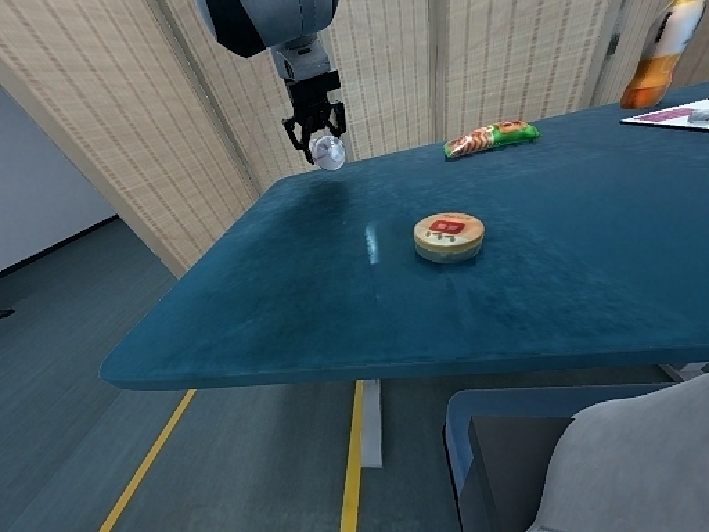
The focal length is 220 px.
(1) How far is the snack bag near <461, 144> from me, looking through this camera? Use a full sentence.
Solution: The snack bag near <461, 144> lies at roughly 522 mm from the camera.
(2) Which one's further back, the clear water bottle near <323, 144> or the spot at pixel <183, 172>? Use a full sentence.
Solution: Of the clear water bottle near <323, 144> and the spot at pixel <183, 172>, the more remote from the camera is the spot at pixel <183, 172>.
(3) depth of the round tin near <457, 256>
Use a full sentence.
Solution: The range from the camera to the round tin near <457, 256> is 246 mm.
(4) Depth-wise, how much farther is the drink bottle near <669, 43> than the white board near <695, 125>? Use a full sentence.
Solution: The difference in camera distance, the drink bottle near <669, 43> minus the white board near <695, 125>, is 73 mm.
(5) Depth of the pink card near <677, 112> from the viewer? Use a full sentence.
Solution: Measured from the camera, the pink card near <677, 112> is 436 mm away.
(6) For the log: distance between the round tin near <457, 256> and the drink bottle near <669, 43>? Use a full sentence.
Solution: The straight-line distance between the round tin near <457, 256> and the drink bottle near <669, 43> is 711 mm.
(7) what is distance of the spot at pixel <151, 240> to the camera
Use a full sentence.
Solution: The camera is separated from the spot at pixel <151, 240> by 717 mm.
